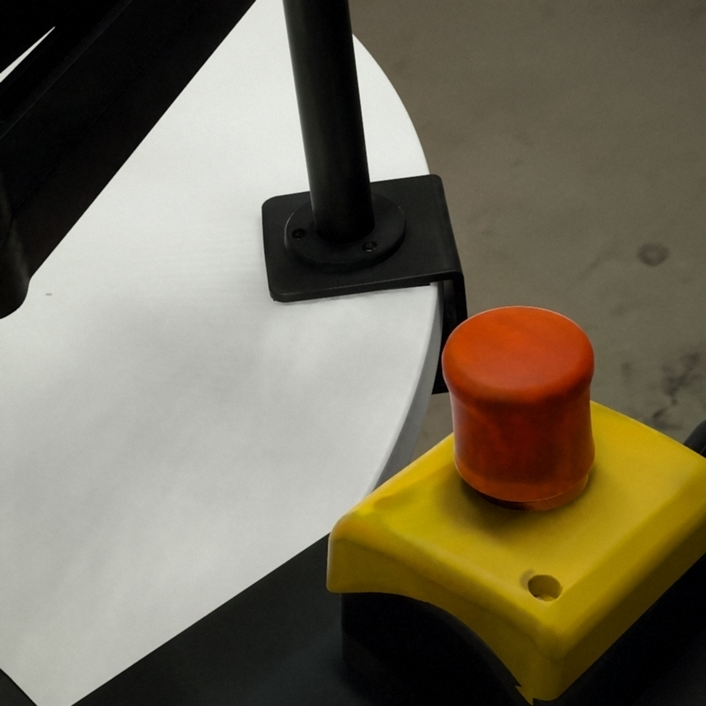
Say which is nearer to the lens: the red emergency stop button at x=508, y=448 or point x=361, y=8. red emergency stop button at x=508, y=448
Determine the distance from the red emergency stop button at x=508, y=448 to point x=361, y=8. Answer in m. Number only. 2.035
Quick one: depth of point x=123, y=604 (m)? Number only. 0.718
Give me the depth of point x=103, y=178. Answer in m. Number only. 0.632
